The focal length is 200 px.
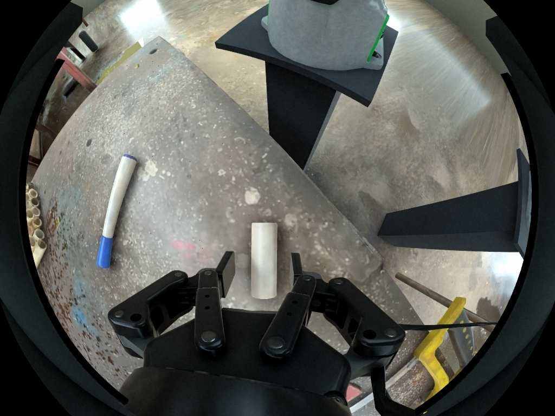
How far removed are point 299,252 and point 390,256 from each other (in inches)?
38.20

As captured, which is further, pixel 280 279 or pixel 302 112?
pixel 302 112

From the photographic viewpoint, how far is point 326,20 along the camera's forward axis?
0.447 feet

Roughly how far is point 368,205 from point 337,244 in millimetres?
884

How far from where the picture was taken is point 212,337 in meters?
0.061

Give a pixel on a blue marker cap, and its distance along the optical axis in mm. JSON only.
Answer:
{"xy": [105, 260], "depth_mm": 164}

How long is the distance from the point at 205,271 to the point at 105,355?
27.1 centimetres

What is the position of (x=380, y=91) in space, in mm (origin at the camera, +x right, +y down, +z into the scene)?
(684, -775, 1068)

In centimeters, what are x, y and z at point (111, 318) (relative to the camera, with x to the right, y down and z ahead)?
(-7.7, 5.1, 6.1)

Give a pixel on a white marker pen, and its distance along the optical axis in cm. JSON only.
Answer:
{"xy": [108, 231], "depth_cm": 16.8}

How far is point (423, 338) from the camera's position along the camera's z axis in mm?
168

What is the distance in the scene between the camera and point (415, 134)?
1031 mm

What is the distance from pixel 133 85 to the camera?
0.210 m

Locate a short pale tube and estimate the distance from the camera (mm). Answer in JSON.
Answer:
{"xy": [266, 234], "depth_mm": 163}

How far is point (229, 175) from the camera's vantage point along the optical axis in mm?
192

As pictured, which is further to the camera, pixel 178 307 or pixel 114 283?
pixel 114 283

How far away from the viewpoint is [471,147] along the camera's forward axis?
1038mm

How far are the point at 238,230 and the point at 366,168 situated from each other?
3.219 feet

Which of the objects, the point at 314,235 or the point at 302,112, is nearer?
the point at 314,235

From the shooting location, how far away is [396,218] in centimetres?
82.4
